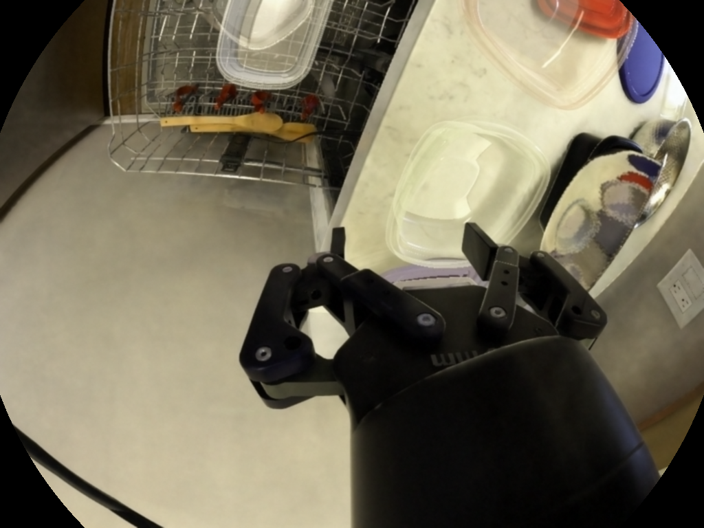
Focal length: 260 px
The range from the camera to the clear lunch box @ (291, 26) is 0.29 m.
The range from the camera to the wooden utensil @ (261, 122) is 0.50 m.
The range from the camera to point (320, 399) is 0.34 m.
The range from the camera to the dishwasher rack @ (377, 62) is 0.41 m.
